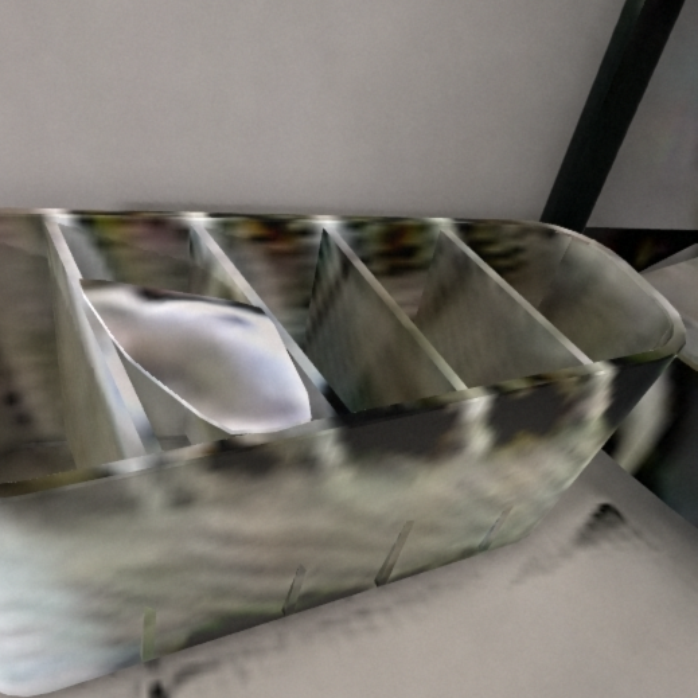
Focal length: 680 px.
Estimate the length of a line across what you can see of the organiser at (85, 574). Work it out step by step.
True size ~ 11.7 cm
Edge pixels: (215, 212), (340, 599)
Size in the image = sqrt((340 - 215)**2 + (599 - 212)**2) = 407 px
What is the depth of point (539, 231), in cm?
21.8
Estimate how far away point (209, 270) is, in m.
0.188
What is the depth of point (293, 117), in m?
0.219
